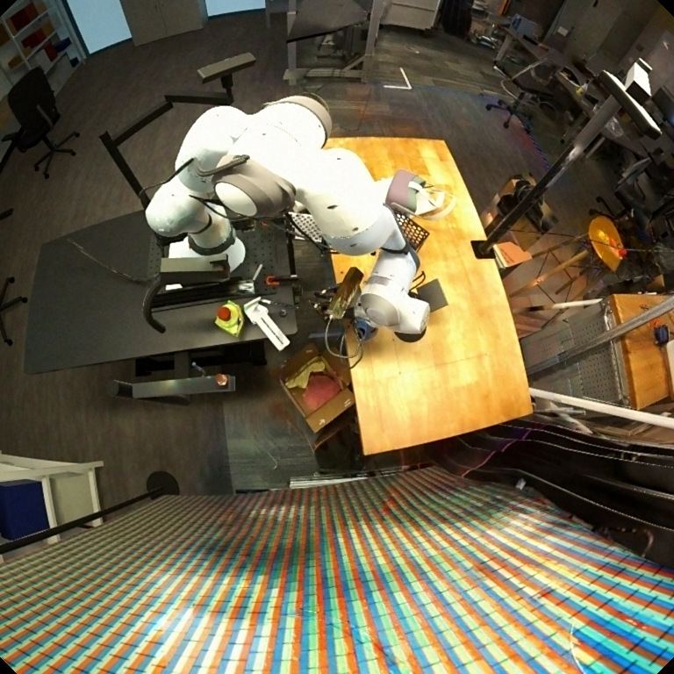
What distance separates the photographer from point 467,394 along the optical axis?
3.042 feet

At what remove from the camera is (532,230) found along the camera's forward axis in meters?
1.238

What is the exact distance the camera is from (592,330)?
115.5 cm

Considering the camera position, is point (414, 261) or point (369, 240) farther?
point (414, 261)

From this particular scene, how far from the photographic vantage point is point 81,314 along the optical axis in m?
0.916

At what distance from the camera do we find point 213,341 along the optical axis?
0.933 m

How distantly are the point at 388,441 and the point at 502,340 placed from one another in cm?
51.1

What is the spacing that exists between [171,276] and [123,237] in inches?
25.20

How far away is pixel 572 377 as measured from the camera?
1305 mm

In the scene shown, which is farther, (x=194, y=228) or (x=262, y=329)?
(x=262, y=329)

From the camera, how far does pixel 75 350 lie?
883 mm

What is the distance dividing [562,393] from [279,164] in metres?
1.699

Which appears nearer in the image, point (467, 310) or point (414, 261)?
point (414, 261)

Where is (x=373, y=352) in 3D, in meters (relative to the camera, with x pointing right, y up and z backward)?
(0.107, -0.045, -0.939)

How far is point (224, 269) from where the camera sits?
654 mm

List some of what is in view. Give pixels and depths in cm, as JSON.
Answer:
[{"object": "black basket", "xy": [415, 248], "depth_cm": 89.0}, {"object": "emergency stop button", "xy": [226, 317], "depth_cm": 85.7}, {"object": "white bracket", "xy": [252, 309], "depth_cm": 96.2}]

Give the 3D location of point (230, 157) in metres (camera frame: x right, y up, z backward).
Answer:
(-0.136, 0.229, -0.350)

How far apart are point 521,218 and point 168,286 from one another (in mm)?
1494
